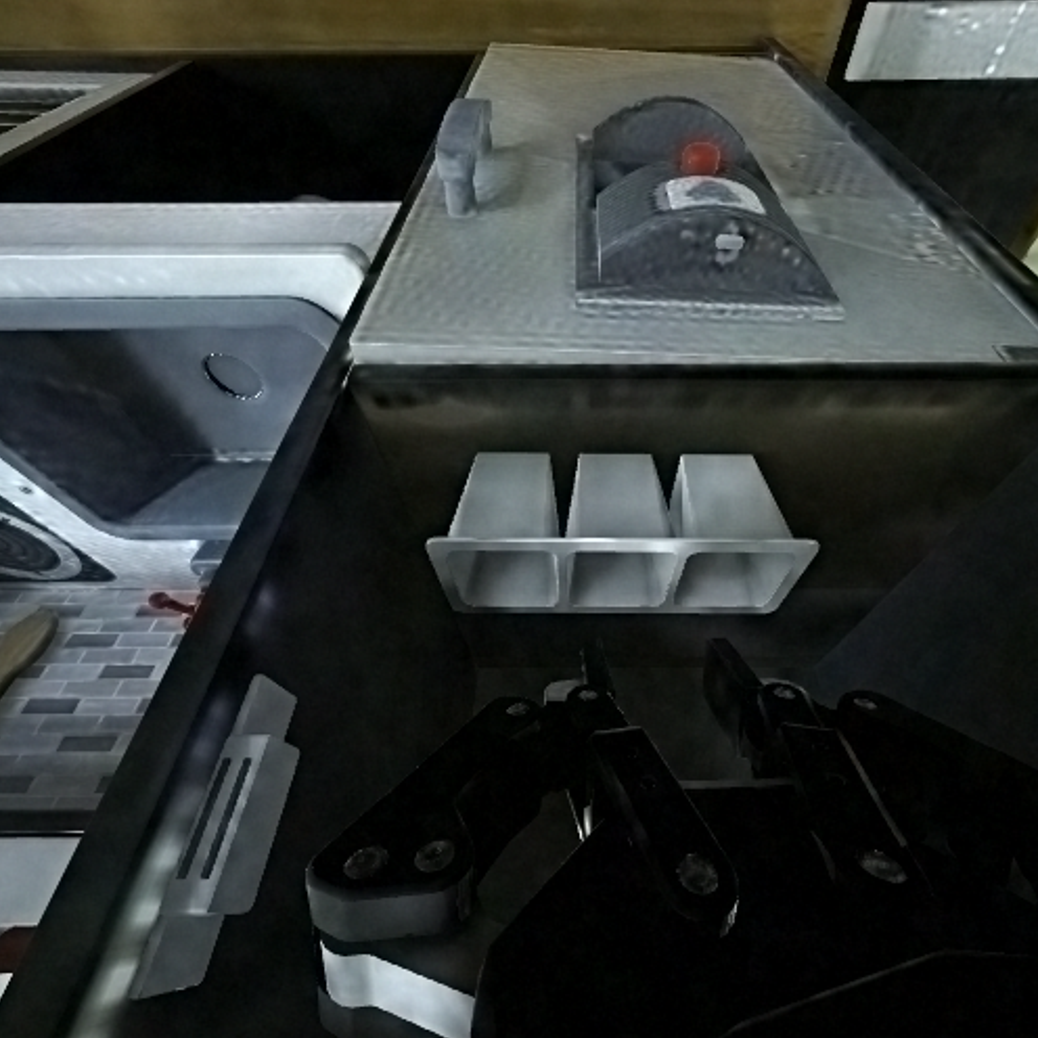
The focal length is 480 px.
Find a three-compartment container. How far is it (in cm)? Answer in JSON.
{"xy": [624, 559], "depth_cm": 21.1}
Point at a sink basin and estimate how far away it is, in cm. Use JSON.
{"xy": [109, 438], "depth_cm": 35.6}
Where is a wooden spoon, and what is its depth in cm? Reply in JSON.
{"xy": [15, 651], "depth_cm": 40.0}
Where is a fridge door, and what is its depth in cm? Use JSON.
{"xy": [643, 160], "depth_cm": 29.4}
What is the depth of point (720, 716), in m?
0.149
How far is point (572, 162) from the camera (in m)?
0.290
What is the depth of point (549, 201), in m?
0.255
